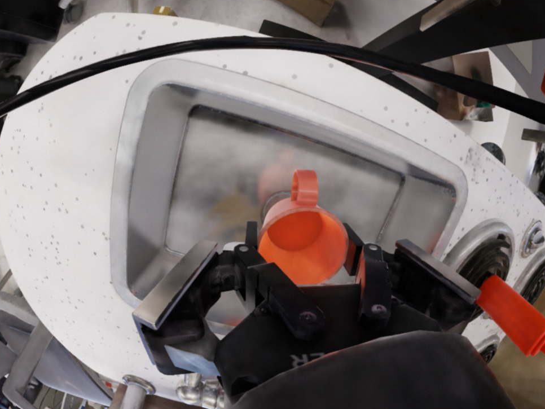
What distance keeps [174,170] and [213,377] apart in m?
0.188

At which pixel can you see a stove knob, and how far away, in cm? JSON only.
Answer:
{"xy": [533, 241], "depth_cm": 16.7}

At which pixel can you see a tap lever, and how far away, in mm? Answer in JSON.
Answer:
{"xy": [199, 392], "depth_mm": 143}

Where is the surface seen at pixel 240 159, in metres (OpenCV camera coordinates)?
(-0.027, -0.038, 0.200)

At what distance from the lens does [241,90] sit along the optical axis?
0.120 meters

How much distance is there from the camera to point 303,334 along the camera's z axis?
0.067 m

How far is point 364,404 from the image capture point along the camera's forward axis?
27 millimetres

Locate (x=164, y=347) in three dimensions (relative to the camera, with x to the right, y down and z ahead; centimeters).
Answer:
(-3.5, 4.7, 6.5)

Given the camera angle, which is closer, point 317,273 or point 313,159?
point 317,273

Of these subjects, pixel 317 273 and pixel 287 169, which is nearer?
pixel 317 273

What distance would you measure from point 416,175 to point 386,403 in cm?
20.4

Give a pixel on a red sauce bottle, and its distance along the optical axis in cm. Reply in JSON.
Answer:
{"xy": [513, 313], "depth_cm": 11.8}

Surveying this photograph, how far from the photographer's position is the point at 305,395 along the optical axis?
0.033 meters

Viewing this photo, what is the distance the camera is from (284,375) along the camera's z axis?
0.040 metres

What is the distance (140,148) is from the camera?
0.130 m

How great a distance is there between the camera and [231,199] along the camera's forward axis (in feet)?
0.692

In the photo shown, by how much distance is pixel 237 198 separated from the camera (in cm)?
21.1

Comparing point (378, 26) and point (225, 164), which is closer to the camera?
point (225, 164)

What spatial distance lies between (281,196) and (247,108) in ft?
0.301

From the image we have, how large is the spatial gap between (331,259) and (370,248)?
0.131ft
